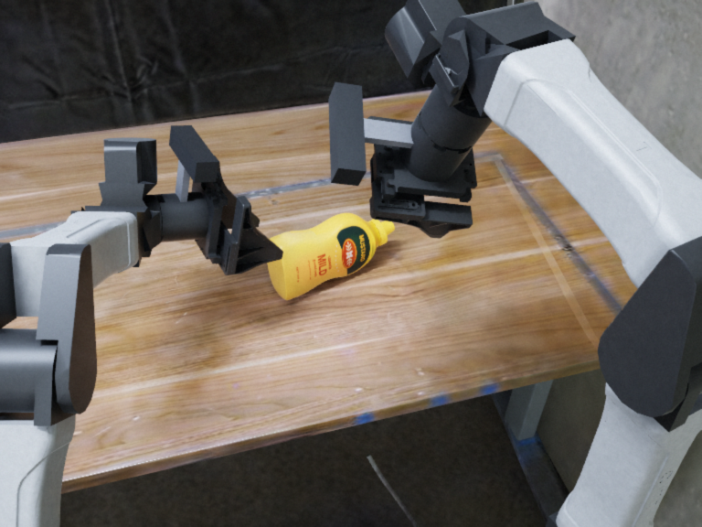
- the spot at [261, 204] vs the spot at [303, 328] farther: the spot at [261, 204]
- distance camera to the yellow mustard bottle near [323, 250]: 1.009 metres
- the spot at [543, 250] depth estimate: 1.136 metres
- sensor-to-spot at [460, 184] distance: 0.683 metres
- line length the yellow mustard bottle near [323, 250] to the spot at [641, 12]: 0.707 metres
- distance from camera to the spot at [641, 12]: 1.234 metres
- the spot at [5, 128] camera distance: 1.292 metres
